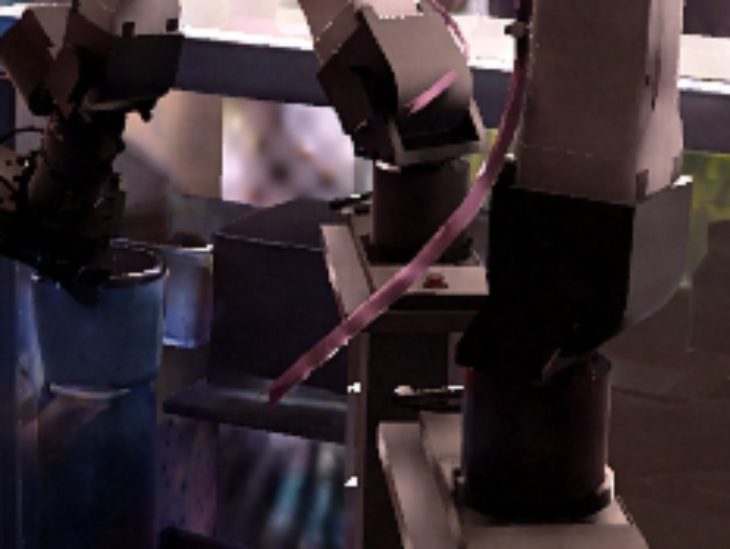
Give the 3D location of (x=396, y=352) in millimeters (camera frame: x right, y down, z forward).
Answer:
(20, 50, 1208)

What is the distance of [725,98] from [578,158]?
62.7cm

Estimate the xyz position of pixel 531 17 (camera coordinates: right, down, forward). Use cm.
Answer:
(6.7, -10.4, 75.9)

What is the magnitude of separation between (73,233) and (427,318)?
1.589 feet

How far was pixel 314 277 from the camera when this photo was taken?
63.26 inches

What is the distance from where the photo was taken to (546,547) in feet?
2.457

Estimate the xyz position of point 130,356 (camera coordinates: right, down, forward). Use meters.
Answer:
(-0.202, 0.070, 1.638)

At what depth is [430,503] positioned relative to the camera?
32.28 inches

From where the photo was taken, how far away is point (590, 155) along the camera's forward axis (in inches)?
28.75

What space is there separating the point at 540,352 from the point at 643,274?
0.051 meters

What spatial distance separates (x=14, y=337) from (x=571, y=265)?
3.259 ft

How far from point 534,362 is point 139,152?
1129 millimetres

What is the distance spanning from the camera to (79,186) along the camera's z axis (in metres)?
1.482

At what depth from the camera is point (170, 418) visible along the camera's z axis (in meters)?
1.979

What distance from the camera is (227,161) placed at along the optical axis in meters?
2.020

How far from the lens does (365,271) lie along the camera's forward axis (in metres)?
1.188

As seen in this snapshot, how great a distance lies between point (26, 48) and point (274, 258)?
28.4cm

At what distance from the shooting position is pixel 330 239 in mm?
1281
